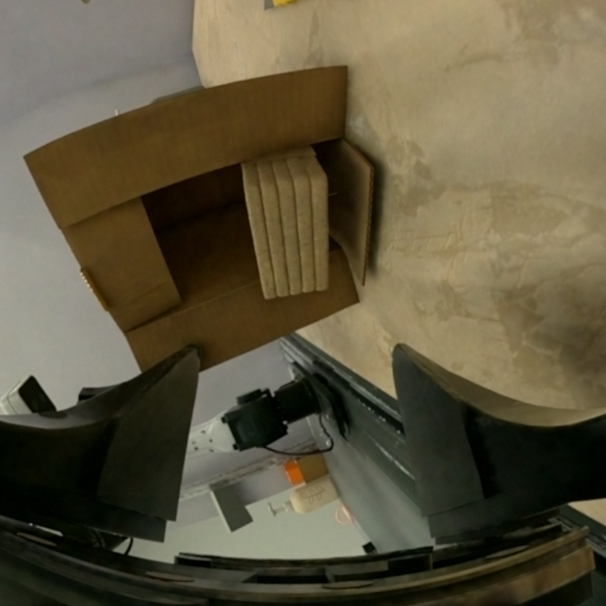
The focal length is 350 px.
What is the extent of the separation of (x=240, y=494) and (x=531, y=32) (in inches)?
41.43

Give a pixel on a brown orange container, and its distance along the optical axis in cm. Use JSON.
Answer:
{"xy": [317, 468], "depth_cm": 88.0}

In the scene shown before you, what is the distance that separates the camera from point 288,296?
11.86 inches

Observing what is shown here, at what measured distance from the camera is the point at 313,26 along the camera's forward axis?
20.4cm

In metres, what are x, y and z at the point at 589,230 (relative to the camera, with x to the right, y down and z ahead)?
(0.107, -0.025, 0.097)

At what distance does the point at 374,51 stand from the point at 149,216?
27.5 cm

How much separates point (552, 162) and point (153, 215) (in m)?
0.351

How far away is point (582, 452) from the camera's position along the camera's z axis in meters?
0.039

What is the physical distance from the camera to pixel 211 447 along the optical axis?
19.71 inches

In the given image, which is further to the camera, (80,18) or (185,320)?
(80,18)

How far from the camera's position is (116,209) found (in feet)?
0.641

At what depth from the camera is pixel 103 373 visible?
28.76 inches

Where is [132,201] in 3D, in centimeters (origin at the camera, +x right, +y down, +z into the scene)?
(-11.0, -6.4, 19.9)

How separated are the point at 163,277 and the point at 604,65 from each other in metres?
0.282

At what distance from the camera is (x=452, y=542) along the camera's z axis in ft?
0.278

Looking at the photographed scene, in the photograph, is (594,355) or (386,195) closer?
(594,355)

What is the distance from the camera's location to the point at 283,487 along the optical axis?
2.990 feet

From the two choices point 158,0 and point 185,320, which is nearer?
point 185,320
